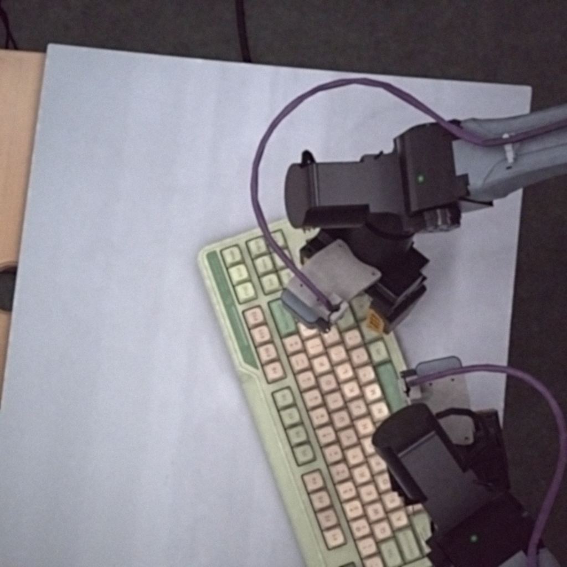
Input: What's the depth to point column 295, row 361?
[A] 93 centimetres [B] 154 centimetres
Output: B
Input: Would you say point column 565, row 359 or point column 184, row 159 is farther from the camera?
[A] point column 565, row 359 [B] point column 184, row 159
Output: A
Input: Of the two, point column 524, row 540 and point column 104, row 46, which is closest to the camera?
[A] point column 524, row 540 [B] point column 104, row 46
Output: A
